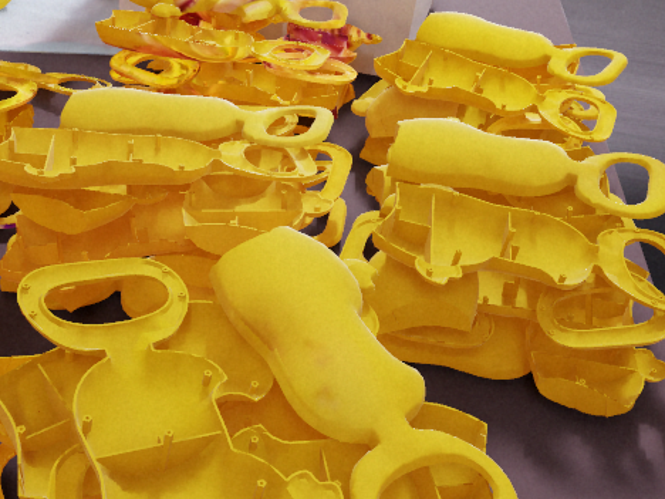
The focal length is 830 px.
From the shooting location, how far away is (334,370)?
0.425 m

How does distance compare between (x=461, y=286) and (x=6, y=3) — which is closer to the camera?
(x=461, y=286)

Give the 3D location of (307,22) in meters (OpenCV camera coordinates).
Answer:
(-0.025, -0.230, 0.836)

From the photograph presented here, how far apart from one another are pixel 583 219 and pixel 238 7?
16.84 inches

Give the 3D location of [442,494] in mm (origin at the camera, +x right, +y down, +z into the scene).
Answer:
(57, 127, 429)

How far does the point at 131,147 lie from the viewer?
58.3 centimetres

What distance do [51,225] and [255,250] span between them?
7.18 inches

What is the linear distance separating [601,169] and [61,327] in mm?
424

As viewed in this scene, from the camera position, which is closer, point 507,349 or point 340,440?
point 340,440

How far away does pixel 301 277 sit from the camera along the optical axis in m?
0.463

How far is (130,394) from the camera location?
1.358 ft

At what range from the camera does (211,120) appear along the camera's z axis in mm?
647

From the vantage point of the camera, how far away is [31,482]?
1.302ft

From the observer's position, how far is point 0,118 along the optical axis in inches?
26.99

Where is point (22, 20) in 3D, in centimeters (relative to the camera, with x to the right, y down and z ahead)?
(-38.6, -28.4, 103.5)

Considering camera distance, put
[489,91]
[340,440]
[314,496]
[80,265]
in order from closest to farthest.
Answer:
[314,496], [340,440], [80,265], [489,91]

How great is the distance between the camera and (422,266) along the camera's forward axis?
20.66 inches

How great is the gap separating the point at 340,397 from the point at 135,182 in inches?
9.57

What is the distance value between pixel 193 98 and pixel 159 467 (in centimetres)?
35.7

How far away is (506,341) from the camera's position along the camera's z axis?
604 millimetres

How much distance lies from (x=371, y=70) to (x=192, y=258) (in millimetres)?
475

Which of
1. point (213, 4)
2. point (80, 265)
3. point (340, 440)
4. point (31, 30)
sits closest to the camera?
point (340, 440)

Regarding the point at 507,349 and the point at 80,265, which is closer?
the point at 80,265
